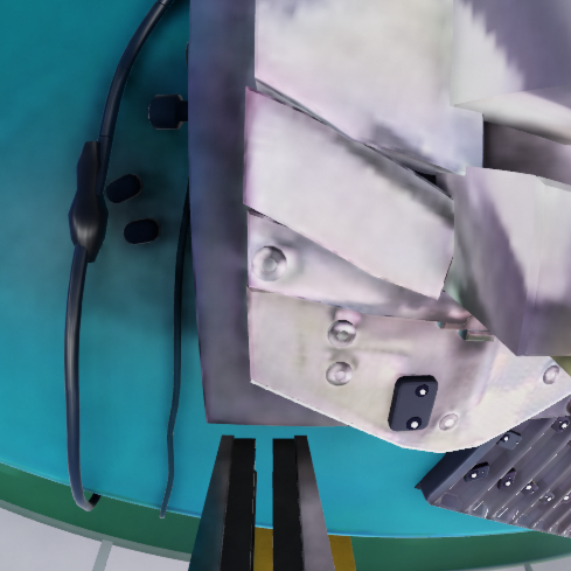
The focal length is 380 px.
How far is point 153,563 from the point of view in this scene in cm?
127.0

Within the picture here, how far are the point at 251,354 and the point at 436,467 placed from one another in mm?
198

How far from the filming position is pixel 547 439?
8.41 inches

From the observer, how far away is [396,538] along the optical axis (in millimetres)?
1360

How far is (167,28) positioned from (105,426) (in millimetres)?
222

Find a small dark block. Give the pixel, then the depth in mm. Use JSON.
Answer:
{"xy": [406, 403], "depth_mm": 101}

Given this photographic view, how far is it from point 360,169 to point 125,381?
18.0 cm

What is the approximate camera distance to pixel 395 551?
4.590ft

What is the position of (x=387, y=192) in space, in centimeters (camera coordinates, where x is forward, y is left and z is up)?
(6.9, -1.9, 1.8)

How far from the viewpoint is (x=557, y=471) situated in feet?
0.73

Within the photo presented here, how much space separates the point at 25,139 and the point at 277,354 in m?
0.17

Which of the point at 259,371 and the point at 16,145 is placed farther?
the point at 16,145

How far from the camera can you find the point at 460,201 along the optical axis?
67 millimetres

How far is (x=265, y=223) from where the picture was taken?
0.08 meters

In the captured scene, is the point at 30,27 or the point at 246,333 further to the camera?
the point at 30,27

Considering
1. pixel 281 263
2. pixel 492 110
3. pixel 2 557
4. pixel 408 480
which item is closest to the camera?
pixel 492 110

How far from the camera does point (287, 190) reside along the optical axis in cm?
6.9

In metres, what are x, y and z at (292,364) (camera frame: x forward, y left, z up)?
(0.100, -0.002, -0.021)

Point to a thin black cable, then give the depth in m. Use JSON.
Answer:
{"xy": [185, 231], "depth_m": 0.166}
